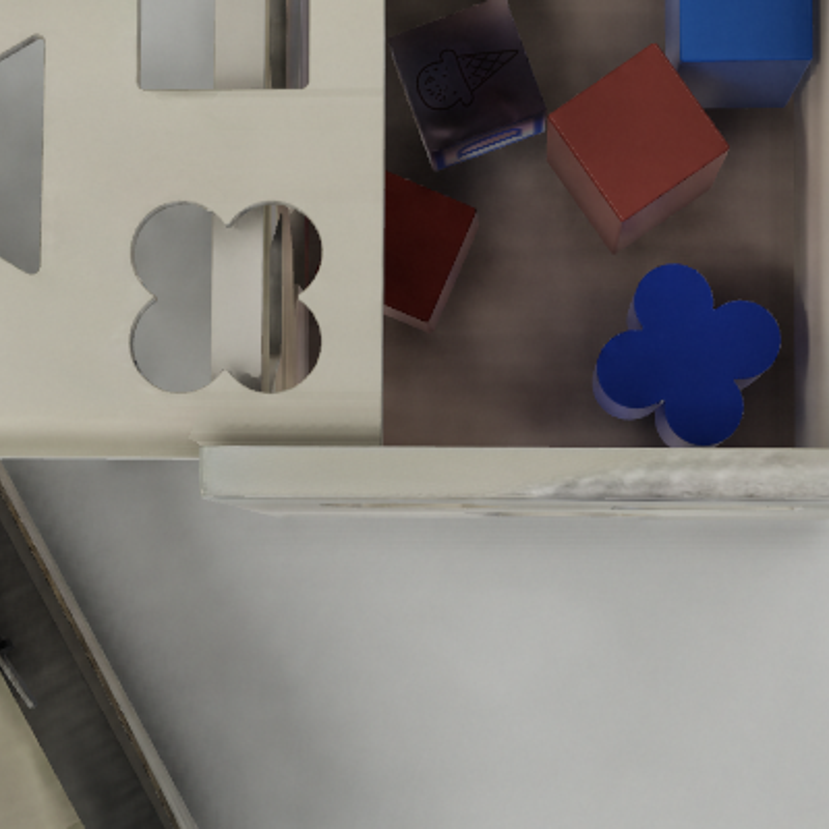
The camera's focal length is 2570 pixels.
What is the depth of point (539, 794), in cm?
63.5
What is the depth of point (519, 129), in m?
0.62
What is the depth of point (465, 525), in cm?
64.1
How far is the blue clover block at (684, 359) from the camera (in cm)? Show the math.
Actual span: about 2.9 cm
Endpoints: (628, 329), (739, 389)
Span in pixels = sqrt((739 - 628)^2 + (389 - 329)^2) = 126 px
Depth = focal length * actual span / span in pixels = 2570 * 2.9 / 126 = 59.2 cm
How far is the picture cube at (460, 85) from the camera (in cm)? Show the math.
Actual span: about 3.0 cm
Endpoints: (408, 105), (528, 61)
Span in pixels = sqrt((528 - 408)^2 + (105 - 61)^2) = 128 px
Depth = focal length * actual span / span in pixels = 2570 * 3.0 / 128 = 60.2 cm
